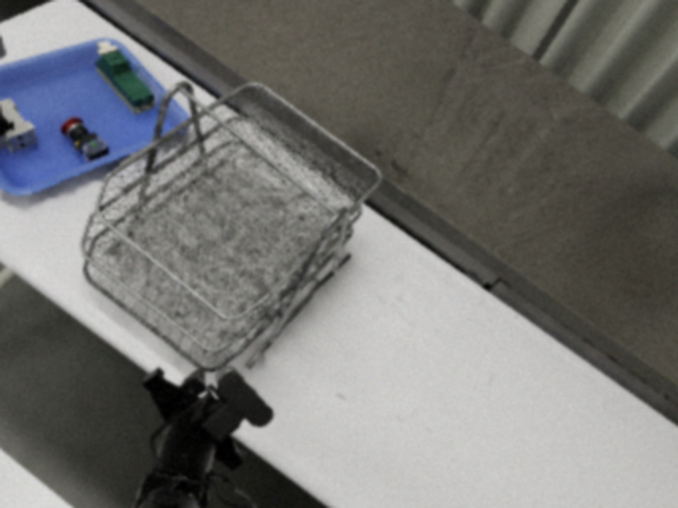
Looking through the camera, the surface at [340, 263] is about 103.1 centimeters away.
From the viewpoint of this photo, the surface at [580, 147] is 124.5 centimeters away.
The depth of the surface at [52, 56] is 109.3 centimeters.
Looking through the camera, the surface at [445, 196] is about 106.8 centimeters away.
